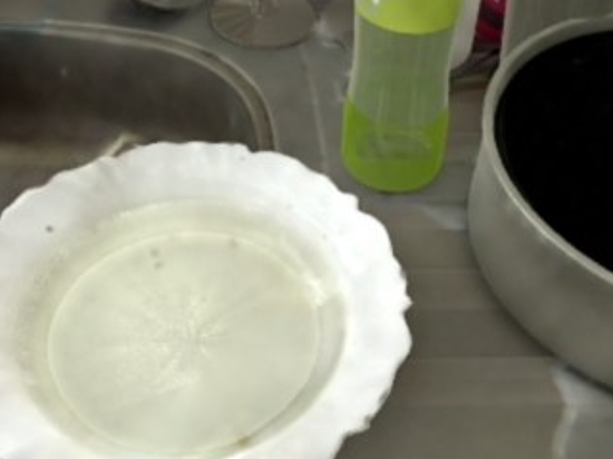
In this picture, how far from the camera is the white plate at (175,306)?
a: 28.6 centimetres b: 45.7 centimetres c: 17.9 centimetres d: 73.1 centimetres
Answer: b
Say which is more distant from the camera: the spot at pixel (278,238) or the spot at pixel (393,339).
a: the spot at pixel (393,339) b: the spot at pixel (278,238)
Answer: b
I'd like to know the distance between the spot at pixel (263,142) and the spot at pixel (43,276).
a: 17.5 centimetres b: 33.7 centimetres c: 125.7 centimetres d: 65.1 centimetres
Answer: a
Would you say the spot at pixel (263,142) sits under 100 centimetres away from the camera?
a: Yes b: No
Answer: a
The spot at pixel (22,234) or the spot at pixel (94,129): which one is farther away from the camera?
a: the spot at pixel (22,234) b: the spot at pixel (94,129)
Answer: b
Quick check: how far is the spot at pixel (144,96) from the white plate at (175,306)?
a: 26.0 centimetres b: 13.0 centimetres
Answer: a
